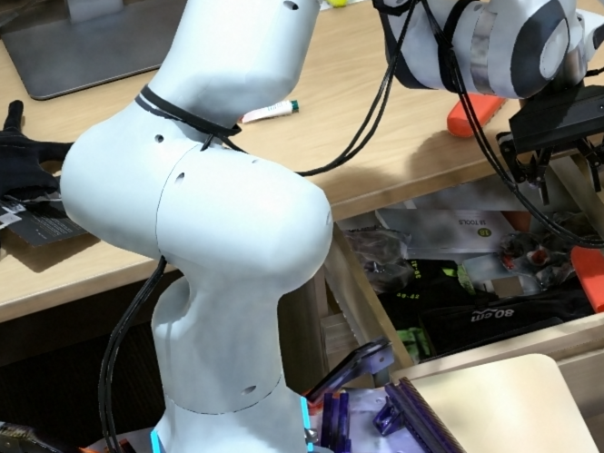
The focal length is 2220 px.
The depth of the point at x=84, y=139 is 1.9 meters.
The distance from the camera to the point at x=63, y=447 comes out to 2.2 meters.
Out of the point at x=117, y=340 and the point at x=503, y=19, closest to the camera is the point at x=117, y=340.
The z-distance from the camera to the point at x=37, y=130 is 2.7 meters.
